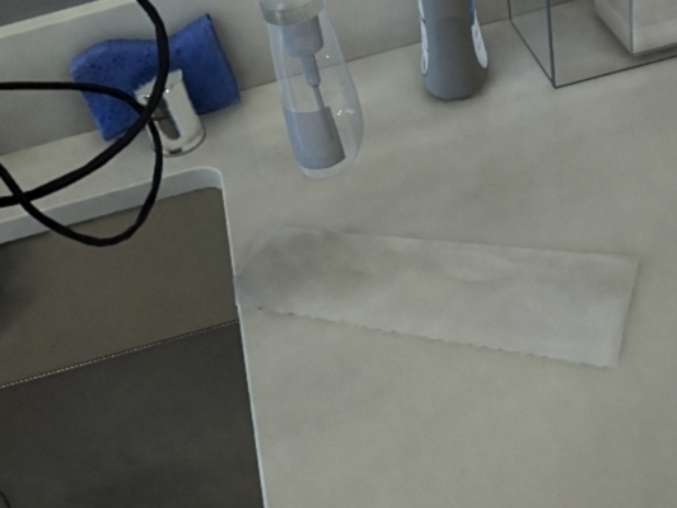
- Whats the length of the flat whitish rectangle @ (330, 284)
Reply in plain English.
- From one end to the other, the flat whitish rectangle @ (330, 284) is roughly 9.4 inches.
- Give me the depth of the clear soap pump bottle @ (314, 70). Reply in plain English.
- The camera's distance to the clear soap pump bottle @ (314, 70) comes out to 24.6 inches.
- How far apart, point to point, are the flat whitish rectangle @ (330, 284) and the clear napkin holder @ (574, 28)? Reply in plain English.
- The vector from the flat whitish rectangle @ (330, 284) to the clear napkin holder @ (574, 28) has a length of 10.1 inches.
